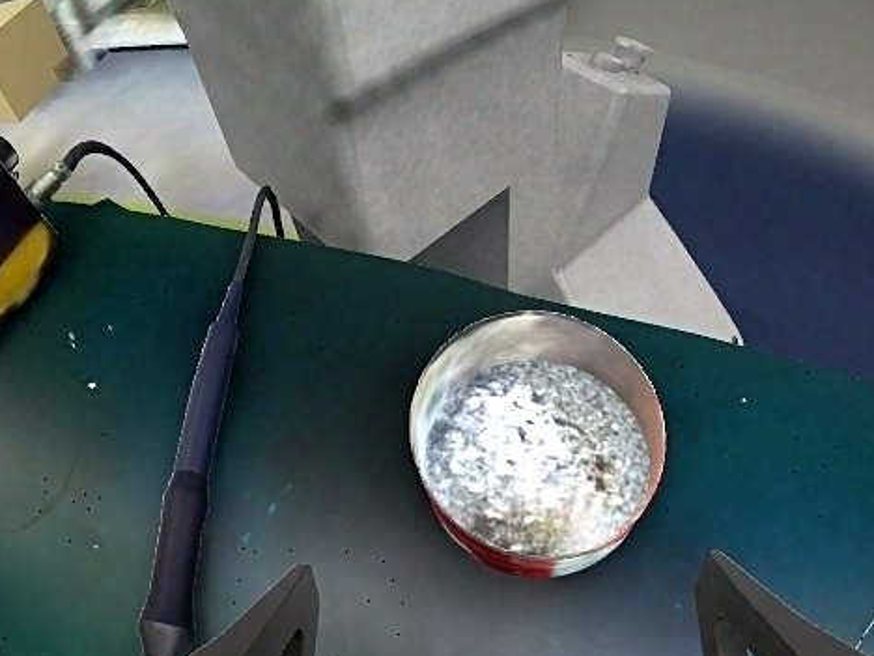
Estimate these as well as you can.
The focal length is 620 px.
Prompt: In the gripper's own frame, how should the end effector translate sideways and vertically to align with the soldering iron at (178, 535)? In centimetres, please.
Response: 11.7 centimeters left; 4.5 centimeters down

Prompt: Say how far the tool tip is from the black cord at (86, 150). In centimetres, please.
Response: About 34.1 centimeters

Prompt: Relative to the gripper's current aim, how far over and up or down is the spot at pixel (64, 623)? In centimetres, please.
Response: 17.9 centimeters left; 8.1 centimeters down

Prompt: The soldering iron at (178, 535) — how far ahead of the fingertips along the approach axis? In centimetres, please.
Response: About 5.3 centimeters

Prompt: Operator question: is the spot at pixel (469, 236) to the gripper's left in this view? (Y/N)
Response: Y

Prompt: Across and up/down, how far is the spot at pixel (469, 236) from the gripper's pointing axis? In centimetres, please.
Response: 1.7 centimeters left; 1.6 centimeters down

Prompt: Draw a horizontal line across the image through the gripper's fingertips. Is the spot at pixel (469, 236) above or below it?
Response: Above

